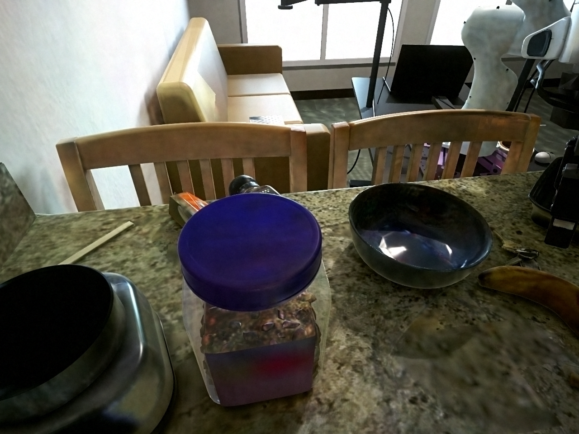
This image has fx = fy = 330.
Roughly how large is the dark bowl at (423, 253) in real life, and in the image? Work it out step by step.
Real size: about 17.8 cm
Opposite edges: (349, 224), (492, 248)
Size in pixels = sqrt((492 - 349)^2 + (248 - 224)^2) = 145 px
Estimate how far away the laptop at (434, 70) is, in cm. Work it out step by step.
Real size: about 34.0 cm
Opposite edges: (395, 69), (469, 71)
Size in pixels = sqrt((469 - 395)^2 + (71 - 69)^2) = 74 px
Distance = focal length * real size / size in pixels = 330 * 34.0 / 74 = 151.6 cm
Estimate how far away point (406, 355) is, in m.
0.37
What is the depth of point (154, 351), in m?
0.30
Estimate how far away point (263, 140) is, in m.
0.67
